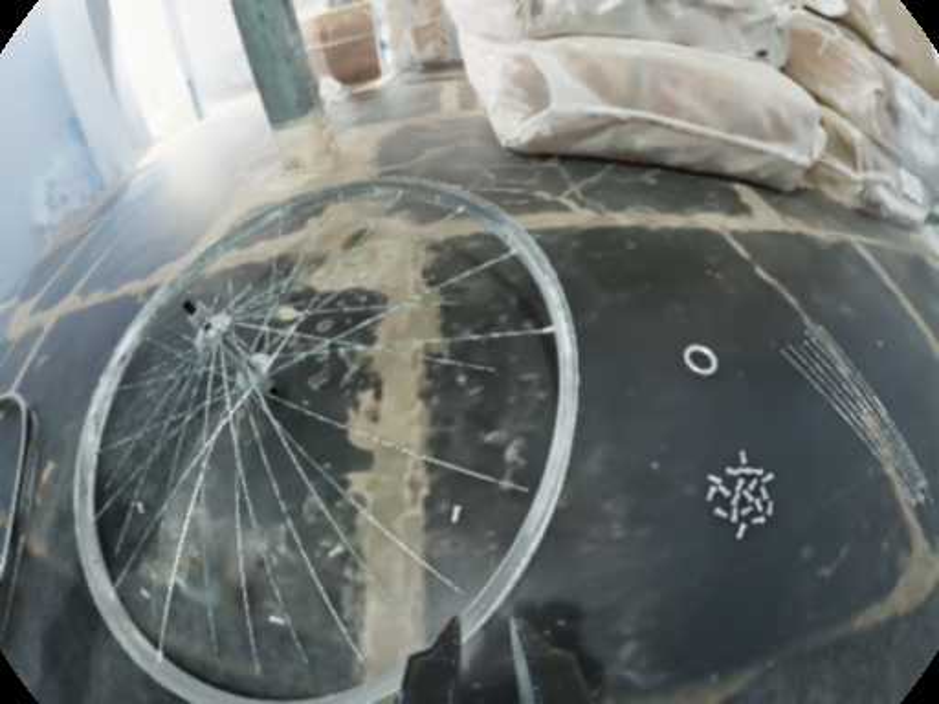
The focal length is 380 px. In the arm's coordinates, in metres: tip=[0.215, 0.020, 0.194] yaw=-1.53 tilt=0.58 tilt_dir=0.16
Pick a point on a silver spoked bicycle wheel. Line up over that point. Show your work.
Silver spoked bicycle wheel: pixel (527, 252)
Where the gripper would land: (493, 620)
Error right in the image ≈ 0.041 m
Error up in the image ≈ 0.277 m
Image right, in the arm's axes = (cos(yaw), sin(yaw)) = (cos(-1.53), sin(-1.53)) = (0.041, -0.999)
Image up, in the arm's axes = (-sin(yaw), cos(yaw)) = (0.999, 0.041)
Move = error right * image right + error up * image up = 0.041 * (0.041, -0.999) + 0.277 * (0.999, 0.041) = (0.278, -0.030) m
Goal = tip + move = (0.215, 0.020) + (0.278, -0.030) = (0.493, -0.010) m
Length of the move = sqrt(0.278^2 + (-0.030)^2) = 0.280 m
Lined up before the move (within 0.02 m)? 0.280 >= 0.02, so no
